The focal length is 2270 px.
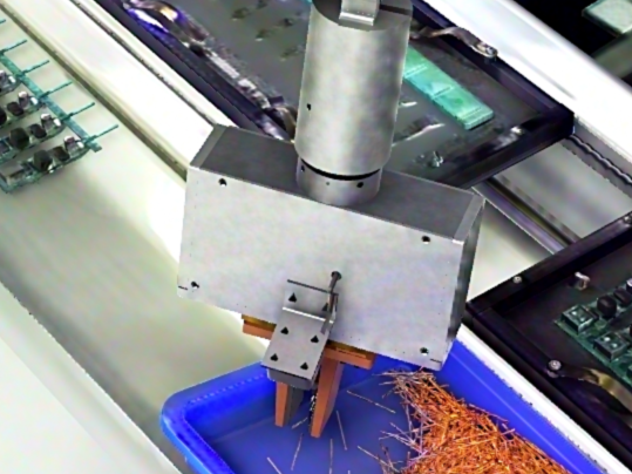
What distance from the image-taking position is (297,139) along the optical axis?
1113 millimetres

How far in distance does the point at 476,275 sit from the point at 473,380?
0.283 metres

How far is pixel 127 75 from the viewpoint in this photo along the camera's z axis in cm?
151.3

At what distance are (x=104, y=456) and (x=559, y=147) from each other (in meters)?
0.356

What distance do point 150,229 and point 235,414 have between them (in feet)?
0.667

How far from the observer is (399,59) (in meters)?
1.077

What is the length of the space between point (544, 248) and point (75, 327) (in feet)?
1.211

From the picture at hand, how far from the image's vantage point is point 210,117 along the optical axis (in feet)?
4.849

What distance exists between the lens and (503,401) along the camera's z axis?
123.9 centimetres

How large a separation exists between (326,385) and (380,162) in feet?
0.474

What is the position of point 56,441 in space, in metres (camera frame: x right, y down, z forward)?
(-0.162, 0.128, 1.432)

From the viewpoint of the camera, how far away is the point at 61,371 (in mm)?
1268

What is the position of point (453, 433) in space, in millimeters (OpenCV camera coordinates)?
(75, 107, 1237)

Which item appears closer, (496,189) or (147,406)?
(147,406)

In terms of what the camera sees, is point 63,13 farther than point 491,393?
Yes

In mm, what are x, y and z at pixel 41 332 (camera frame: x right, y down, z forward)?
(-152, 53, 1268)

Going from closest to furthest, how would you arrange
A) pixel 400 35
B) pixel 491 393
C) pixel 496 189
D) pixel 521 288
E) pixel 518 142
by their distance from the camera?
pixel 400 35 → pixel 491 393 → pixel 521 288 → pixel 518 142 → pixel 496 189

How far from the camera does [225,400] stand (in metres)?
1.224

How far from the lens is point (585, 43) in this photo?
1921 mm

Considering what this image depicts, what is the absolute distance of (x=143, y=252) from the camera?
54.46 inches

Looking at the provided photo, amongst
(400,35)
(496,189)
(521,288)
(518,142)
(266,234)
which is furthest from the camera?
(496,189)

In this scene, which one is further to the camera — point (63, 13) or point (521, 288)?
point (63, 13)

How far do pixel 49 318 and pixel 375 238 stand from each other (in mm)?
293
